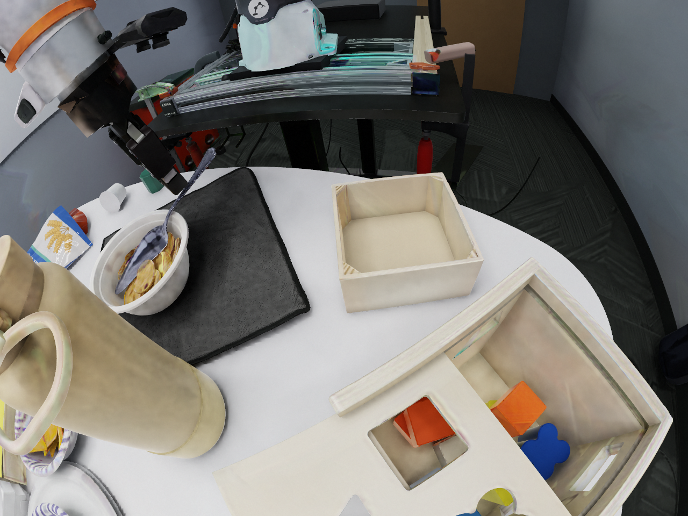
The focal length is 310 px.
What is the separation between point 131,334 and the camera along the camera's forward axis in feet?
0.525

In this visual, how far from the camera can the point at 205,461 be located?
22.3 cm

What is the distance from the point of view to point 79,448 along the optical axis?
219 mm

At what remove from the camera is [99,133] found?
1.375 metres

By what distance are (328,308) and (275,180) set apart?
0.244 m

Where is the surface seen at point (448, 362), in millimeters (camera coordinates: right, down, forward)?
(52, 51, 139)

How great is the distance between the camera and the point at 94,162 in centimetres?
139.1

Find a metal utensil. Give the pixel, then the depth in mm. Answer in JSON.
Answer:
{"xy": [153, 246], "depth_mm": 333}

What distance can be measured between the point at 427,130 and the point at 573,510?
501mm

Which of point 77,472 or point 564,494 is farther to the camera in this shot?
point 77,472

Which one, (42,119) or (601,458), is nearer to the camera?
(601,458)

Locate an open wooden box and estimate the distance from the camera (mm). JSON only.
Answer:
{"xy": [438, 259], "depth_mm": 330}

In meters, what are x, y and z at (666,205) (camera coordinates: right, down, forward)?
(1.557, -0.256, 0.869)

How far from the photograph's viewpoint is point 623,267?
106.3cm

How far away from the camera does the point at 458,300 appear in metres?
0.301

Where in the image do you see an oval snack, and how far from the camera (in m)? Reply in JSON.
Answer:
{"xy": [149, 267], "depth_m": 0.314}

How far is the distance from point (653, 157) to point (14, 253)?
2.013 m

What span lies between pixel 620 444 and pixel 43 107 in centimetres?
50.5

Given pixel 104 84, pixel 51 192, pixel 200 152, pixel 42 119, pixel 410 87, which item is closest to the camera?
pixel 104 84

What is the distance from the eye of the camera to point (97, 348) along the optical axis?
120 mm
